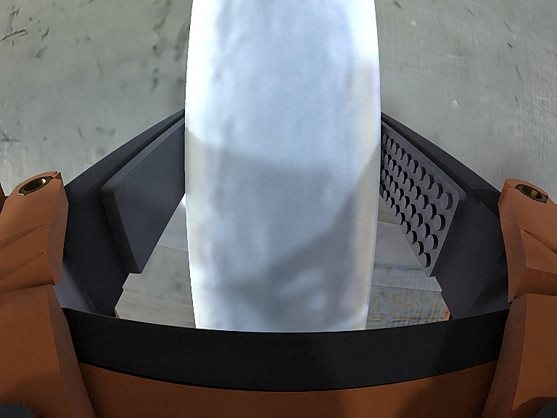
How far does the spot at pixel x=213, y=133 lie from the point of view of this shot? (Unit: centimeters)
8.0 centimeters.
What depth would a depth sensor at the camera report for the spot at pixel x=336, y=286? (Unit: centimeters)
8.8 centimeters.
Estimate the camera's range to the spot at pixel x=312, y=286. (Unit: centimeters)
8.8 centimeters.
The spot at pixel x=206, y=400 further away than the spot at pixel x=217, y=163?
No.
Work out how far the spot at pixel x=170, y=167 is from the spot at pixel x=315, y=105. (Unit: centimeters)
4.4 centimeters.
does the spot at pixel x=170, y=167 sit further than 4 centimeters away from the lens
Yes.
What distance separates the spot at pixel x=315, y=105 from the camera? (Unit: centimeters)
7.9 centimeters.
